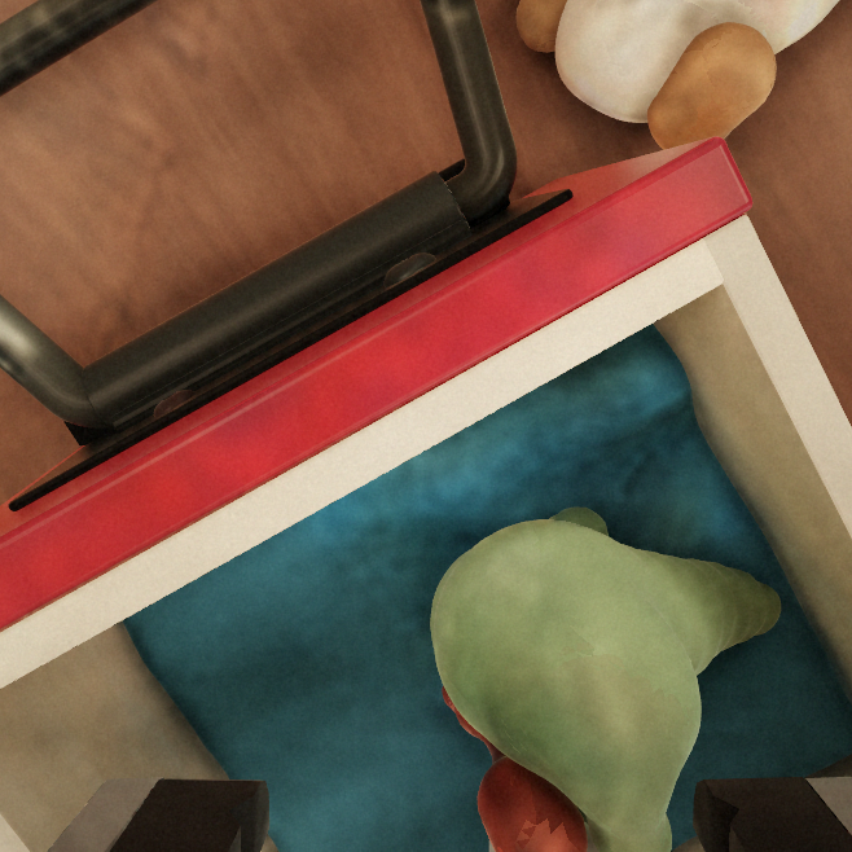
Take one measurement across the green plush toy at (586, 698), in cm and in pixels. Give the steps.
True size ≈ 3.5 cm
Edge pixels: (431, 636), (695, 742)
Apparent size = √((695 − 431)² + (742 − 636)²) = 284 px
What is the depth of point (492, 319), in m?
0.091
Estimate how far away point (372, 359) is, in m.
0.091
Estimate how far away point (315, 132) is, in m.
0.168
